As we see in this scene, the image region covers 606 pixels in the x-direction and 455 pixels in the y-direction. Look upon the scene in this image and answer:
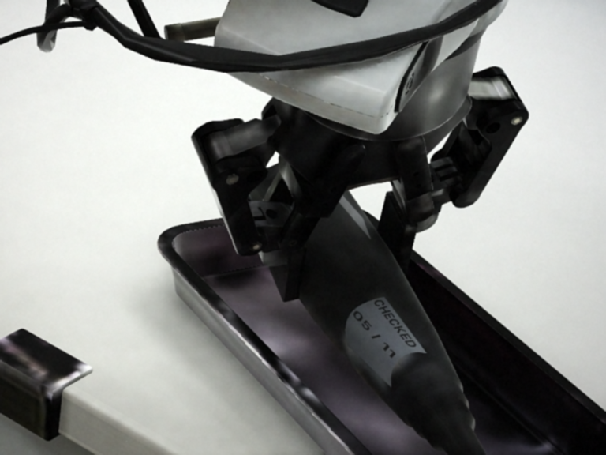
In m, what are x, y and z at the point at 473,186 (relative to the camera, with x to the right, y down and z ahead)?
(0.073, -0.018, 0.679)

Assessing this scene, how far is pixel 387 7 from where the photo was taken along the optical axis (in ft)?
1.705

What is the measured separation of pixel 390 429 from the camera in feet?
2.240

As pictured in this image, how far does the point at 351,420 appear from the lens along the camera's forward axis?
684 mm

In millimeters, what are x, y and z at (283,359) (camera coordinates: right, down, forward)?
(-9, 59, 718)

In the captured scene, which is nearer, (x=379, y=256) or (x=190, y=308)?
(x=379, y=256)

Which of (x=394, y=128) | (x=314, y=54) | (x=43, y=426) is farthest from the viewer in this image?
(x=43, y=426)

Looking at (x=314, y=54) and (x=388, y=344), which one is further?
(x=388, y=344)

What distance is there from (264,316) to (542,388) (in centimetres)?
13.6

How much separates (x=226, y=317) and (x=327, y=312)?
0.047 m

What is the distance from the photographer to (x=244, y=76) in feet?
1.718

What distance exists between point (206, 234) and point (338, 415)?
12.5 cm

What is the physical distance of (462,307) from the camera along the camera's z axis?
2.415ft

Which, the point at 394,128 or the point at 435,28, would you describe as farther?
the point at 394,128

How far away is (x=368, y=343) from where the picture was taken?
2.143ft

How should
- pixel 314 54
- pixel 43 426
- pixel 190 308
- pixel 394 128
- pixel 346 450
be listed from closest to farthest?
pixel 314 54
pixel 394 128
pixel 346 450
pixel 43 426
pixel 190 308

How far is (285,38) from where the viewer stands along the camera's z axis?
515 millimetres

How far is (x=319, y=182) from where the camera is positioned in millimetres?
638

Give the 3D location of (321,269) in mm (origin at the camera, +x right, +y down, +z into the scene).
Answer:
(8, 18, 688)

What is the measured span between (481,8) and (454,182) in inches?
6.82

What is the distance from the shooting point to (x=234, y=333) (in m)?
0.703

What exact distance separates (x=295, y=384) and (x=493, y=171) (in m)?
0.123

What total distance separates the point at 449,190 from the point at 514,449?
11.4 cm
